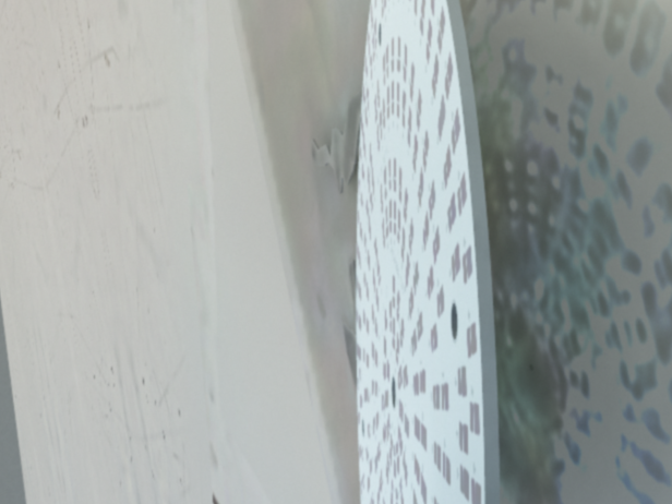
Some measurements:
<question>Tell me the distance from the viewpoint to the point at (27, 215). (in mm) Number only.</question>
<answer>732</answer>
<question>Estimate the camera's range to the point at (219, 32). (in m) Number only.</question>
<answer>0.288</answer>
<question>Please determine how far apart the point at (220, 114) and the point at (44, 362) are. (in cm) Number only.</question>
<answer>51.9</answer>
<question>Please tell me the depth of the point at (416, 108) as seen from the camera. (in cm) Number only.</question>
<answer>12.5</answer>
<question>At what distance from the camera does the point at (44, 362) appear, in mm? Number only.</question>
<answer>778</answer>
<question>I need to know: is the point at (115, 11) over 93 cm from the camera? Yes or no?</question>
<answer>no</answer>
